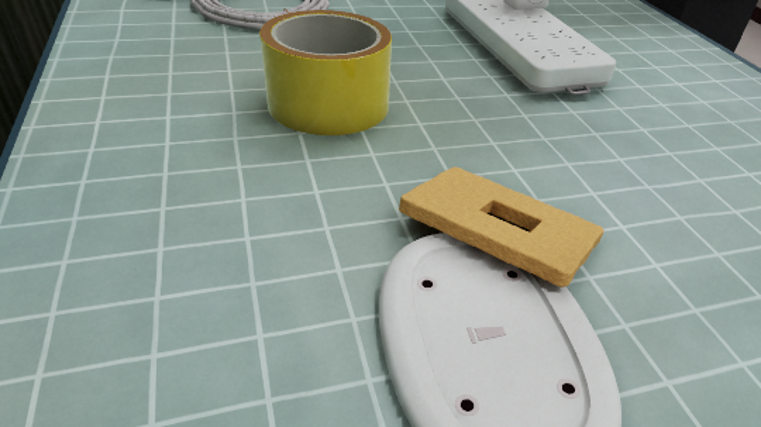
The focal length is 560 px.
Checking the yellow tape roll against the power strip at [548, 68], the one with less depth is the yellow tape roll.
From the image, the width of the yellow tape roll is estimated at 9.5 cm.
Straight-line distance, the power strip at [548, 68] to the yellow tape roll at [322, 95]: 21.2 cm.
